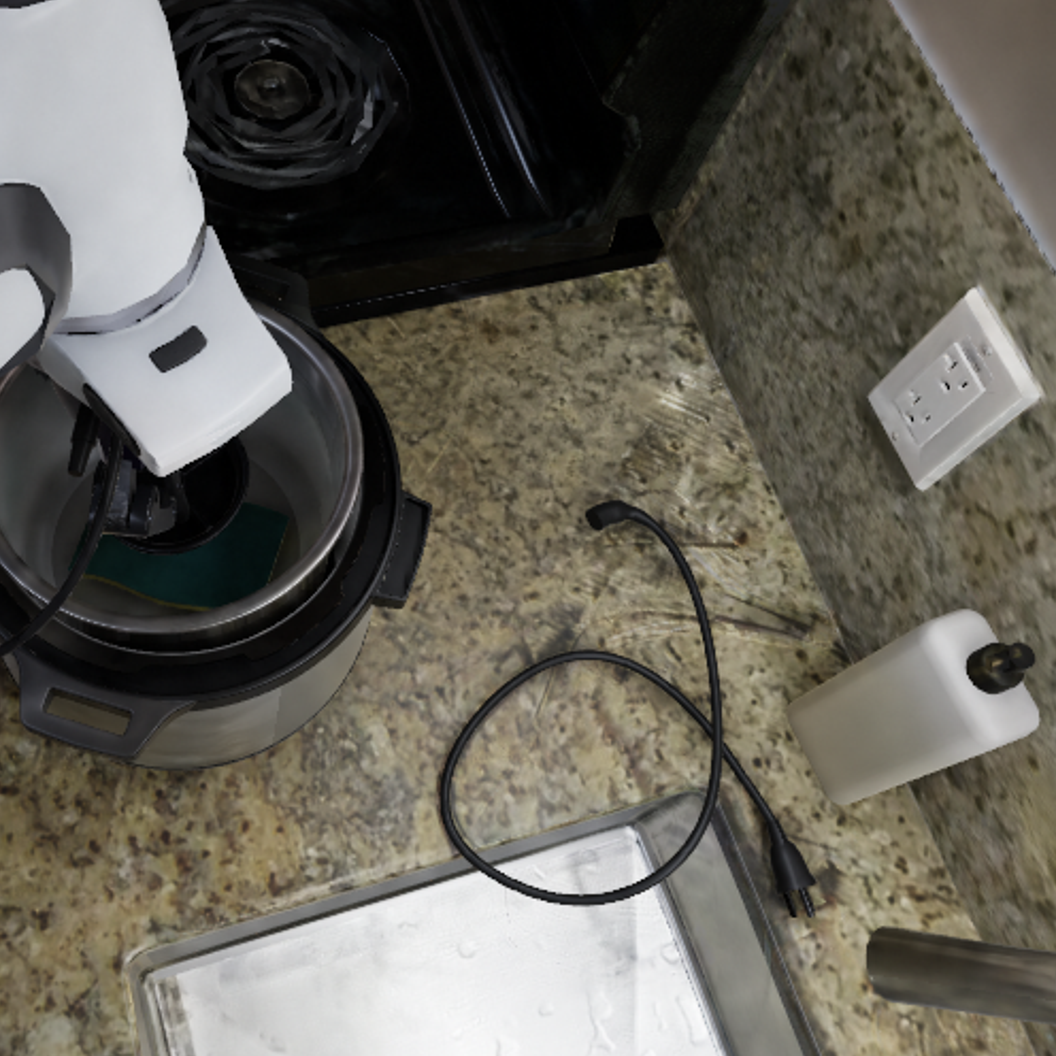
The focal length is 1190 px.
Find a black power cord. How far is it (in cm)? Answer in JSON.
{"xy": [790, 873], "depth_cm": 73.5}
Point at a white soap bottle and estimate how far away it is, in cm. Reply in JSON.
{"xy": [852, 737], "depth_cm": 73.0}
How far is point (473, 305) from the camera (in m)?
0.914
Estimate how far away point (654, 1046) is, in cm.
84.7
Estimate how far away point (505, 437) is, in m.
0.867
